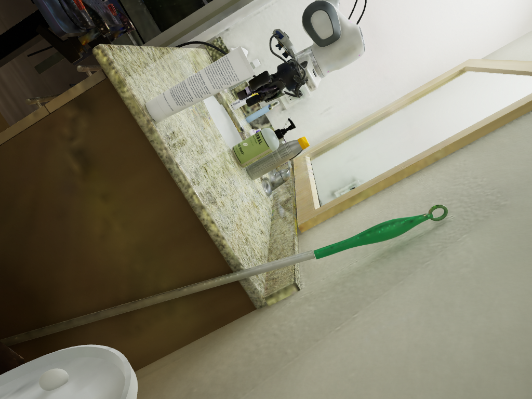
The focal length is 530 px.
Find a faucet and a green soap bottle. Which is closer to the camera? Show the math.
Faucet: pixel (278, 181), depth ≈ 169.1 cm
Green soap bottle: pixel (262, 137), depth ≈ 145.2 cm
Compare the depths: 145.2 < 169.1
Answer: green soap bottle
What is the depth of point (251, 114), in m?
2.08
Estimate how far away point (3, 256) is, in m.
1.04
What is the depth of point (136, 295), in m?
1.05
